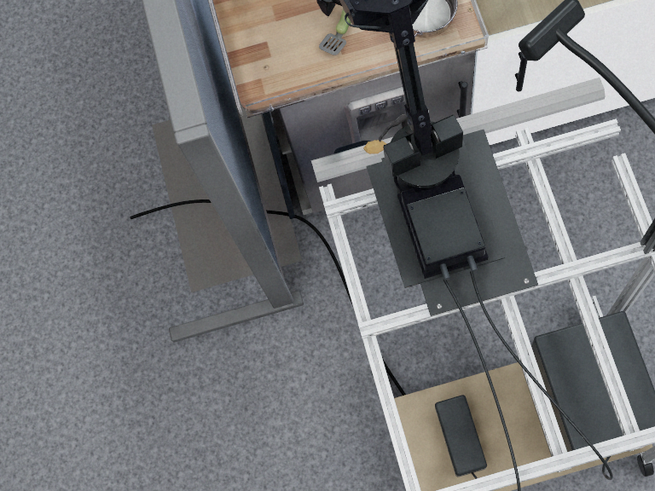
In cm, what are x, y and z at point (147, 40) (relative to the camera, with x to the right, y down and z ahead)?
(-40.8, -46.6, 235.8)

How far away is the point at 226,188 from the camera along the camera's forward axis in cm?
148.9

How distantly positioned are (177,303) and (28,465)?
1.426ft

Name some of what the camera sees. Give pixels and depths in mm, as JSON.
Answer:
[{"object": "spatula", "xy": [344, 26], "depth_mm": 1624}]

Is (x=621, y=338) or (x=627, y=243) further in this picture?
(x=627, y=243)

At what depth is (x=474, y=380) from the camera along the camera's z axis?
77.18 inches

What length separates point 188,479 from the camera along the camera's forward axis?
2.04 meters

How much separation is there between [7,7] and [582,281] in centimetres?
157.1

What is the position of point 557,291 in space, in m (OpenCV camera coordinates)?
(0.467, 0.095, 2.087)

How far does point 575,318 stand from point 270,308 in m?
0.62

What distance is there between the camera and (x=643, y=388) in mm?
1668

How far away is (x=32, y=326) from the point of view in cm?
217.3

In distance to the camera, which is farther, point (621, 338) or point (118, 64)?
point (118, 64)

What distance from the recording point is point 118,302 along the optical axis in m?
2.17

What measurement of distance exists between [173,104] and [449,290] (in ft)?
1.51

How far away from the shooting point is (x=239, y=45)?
164.9 cm

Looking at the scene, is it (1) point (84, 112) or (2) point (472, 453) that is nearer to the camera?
(2) point (472, 453)

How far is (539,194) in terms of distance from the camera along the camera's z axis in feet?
5.06
